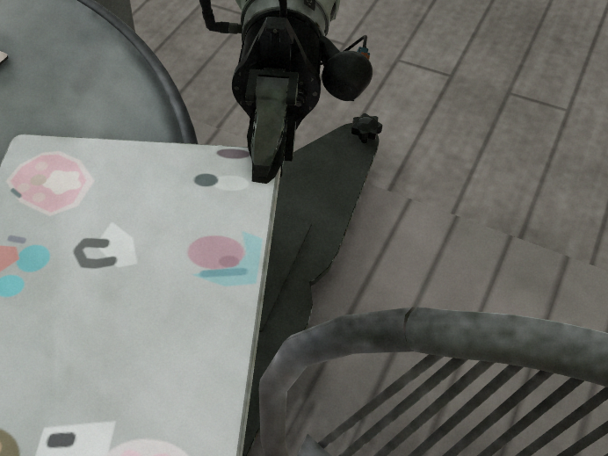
The front-to-back separation from point (351, 324) back to point (501, 11) is 136.7 centimetres.
The front-to-back separation from point (123, 153) back to point (3, 85) is 9.0 centimetres.
The front-to-back separation from point (162, 364) back to point (159, 104) is 19.4 centimetres.
